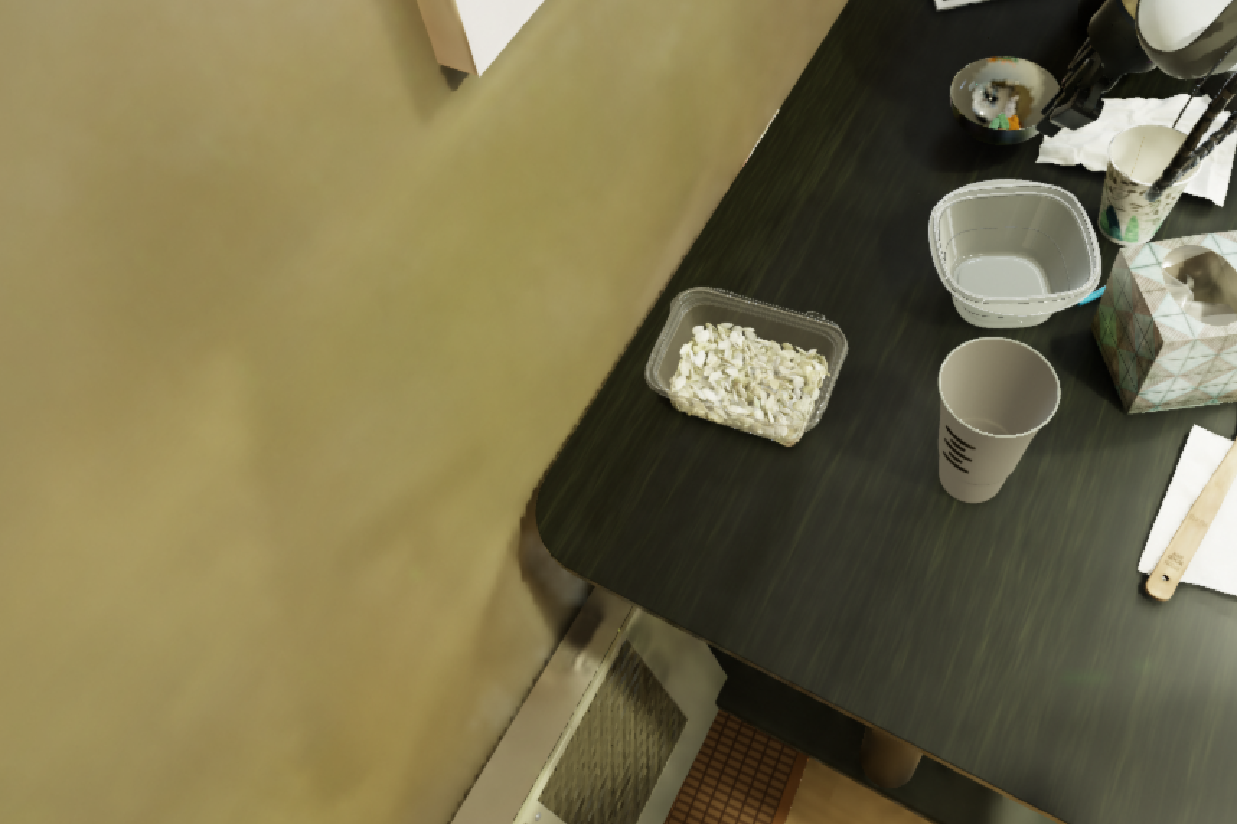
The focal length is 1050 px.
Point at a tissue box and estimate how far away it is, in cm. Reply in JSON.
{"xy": [1200, 368], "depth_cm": 96.6}
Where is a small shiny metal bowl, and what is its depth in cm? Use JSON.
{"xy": [991, 97], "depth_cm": 128.3}
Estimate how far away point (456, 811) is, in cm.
124.9
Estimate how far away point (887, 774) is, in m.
1.444
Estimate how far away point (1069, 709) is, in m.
0.893
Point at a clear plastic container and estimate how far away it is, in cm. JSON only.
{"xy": [1027, 267], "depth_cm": 115.0}
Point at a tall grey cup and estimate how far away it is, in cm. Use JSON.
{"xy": [995, 401], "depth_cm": 97.1}
